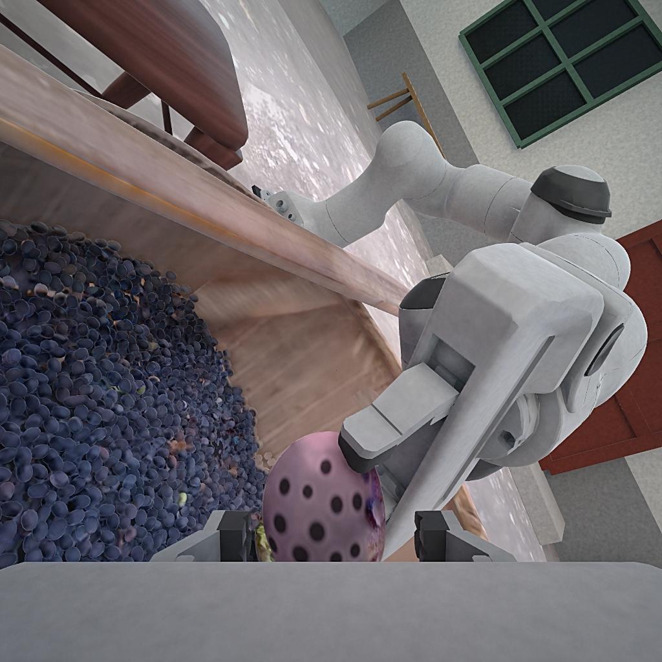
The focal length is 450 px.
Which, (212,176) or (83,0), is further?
(83,0)

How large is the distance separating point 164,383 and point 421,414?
0.457 m

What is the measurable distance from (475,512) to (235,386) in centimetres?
37.9

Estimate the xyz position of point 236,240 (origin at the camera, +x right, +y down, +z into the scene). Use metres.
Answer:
(-0.081, -0.078, 0.385)

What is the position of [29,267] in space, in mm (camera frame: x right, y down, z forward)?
(-281, -59, 416)

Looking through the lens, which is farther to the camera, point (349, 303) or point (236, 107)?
point (236, 107)

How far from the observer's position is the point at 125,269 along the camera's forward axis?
52.0 centimetres

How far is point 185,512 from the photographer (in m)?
0.510

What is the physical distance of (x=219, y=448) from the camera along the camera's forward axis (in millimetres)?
632

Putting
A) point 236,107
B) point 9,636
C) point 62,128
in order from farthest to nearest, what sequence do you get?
point 236,107 > point 62,128 > point 9,636

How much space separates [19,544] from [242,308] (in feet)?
1.263

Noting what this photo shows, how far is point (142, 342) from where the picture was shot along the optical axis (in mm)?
521

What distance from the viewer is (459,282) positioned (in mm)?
170

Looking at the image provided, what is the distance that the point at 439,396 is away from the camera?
0.181m

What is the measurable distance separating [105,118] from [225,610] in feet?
1.002

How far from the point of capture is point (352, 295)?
564 millimetres

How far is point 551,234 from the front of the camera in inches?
24.24
